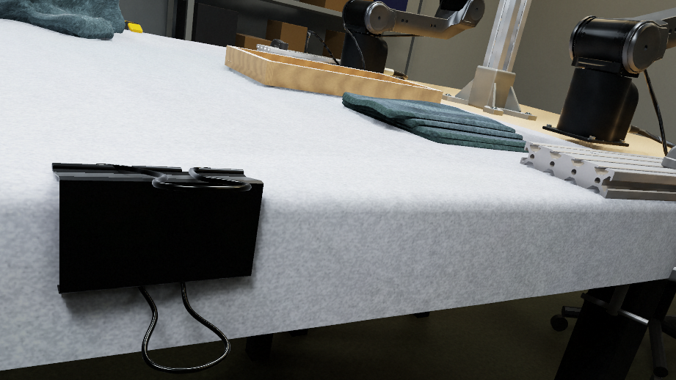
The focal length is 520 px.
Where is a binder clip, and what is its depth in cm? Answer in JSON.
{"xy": [194, 233], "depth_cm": 20.1}
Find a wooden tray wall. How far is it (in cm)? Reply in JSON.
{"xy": [241, 56], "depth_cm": 63.1}
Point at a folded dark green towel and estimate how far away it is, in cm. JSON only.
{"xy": [489, 135], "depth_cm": 48.5}
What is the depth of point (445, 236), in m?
0.281
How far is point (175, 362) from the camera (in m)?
1.276
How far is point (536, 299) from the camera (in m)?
2.095
